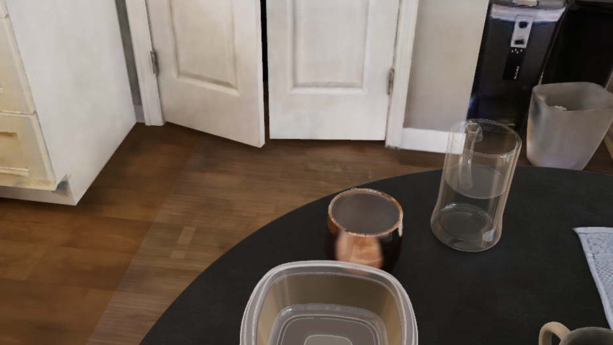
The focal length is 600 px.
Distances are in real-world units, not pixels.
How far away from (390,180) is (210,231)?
111.5 cm

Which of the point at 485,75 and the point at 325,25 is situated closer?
the point at 325,25

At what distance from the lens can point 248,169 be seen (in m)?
2.196

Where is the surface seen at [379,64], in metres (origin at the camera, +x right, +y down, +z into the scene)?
(0.260, -0.385, 2.137)

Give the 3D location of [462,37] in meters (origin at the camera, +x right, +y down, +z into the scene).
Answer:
(0.532, -0.462, 2.044)

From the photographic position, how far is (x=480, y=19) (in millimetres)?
2000

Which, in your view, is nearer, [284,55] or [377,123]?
[284,55]

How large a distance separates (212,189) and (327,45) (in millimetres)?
645

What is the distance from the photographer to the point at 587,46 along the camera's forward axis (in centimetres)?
217.6

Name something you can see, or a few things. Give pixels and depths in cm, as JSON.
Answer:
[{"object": "clear glass container", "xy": [484, 147], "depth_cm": 77.9}, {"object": "copper mug", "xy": [359, 221], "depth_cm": 75.8}, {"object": "waste basket", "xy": [553, 115], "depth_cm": 203.3}]

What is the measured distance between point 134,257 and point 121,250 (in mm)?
58

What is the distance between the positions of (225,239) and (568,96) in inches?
53.57

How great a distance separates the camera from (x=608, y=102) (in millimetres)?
2129

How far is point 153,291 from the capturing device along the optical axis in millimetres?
1709

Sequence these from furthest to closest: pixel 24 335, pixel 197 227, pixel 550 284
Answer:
pixel 197 227 → pixel 24 335 → pixel 550 284

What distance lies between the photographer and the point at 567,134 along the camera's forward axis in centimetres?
207.1

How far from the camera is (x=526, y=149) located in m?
2.343

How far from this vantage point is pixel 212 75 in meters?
2.181
